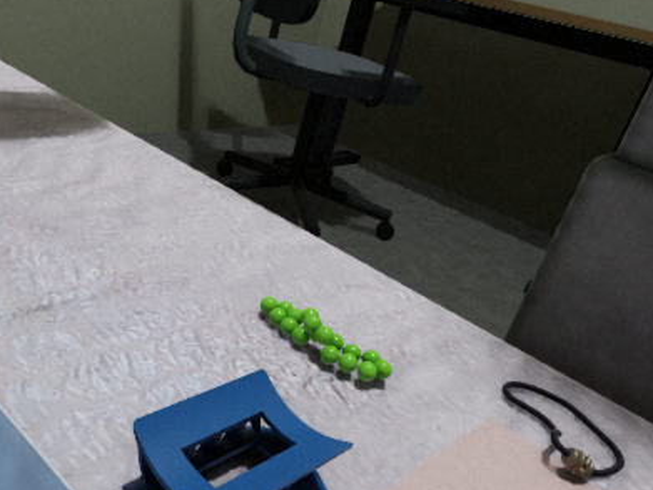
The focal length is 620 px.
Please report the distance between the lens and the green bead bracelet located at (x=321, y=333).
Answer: The camera is separated from the green bead bracelet located at (x=321, y=333) by 322 millimeters.
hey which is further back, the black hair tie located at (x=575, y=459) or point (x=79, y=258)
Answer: When the black hair tie located at (x=575, y=459) and point (x=79, y=258) are compared by camera distance, the farther is point (x=79, y=258).
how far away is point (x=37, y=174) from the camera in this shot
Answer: Relative to the camera, point (x=37, y=174) sits at a depth of 436 millimeters.
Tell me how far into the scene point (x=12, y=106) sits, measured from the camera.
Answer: From the lens, point (x=12, y=106) is about 569 millimeters away.
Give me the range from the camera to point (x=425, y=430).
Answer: From where the picture was taken, point (x=425, y=430) is about 303 millimeters away.
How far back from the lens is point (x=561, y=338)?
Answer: From the lens, point (x=561, y=338) is about 452 millimeters away.
